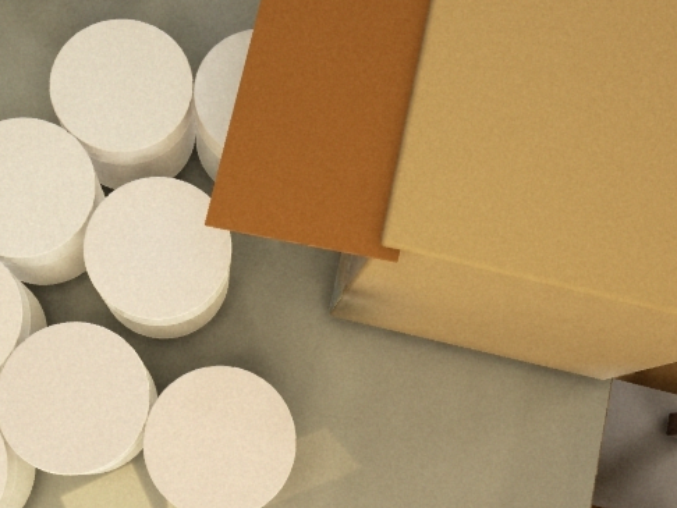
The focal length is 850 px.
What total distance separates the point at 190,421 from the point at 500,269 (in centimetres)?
22.4

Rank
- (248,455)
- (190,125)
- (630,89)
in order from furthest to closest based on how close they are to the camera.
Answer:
(190,125), (248,455), (630,89)

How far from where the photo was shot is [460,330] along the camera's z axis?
62.3 cm

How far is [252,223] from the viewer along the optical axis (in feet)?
1.56

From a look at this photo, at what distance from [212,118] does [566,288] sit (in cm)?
27.2

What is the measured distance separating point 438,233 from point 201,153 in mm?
258

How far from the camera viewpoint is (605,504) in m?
1.43

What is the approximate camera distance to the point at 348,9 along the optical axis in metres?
0.51

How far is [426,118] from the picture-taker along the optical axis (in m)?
0.49

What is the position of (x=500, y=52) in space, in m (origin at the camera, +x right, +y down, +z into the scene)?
(0.092, -0.115, 0.506)

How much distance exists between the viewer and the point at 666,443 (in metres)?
1.47

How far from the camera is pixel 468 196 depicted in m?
0.48

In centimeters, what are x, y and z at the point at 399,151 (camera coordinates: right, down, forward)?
(3.3, -5.7, 48.7)

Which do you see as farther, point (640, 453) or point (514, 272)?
point (640, 453)

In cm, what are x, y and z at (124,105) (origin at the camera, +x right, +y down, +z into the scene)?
(-15.1, -10.5, 59.5)

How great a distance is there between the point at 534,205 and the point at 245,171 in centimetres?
16.2

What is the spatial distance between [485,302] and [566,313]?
0.05 meters

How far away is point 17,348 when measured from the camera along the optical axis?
1.780ft

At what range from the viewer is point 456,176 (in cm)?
48.3

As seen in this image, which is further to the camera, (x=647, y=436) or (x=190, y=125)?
(x=647, y=436)

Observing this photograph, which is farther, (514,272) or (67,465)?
(67,465)

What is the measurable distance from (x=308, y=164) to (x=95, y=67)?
20.9 centimetres

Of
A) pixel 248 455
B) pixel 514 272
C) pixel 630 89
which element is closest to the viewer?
pixel 514 272
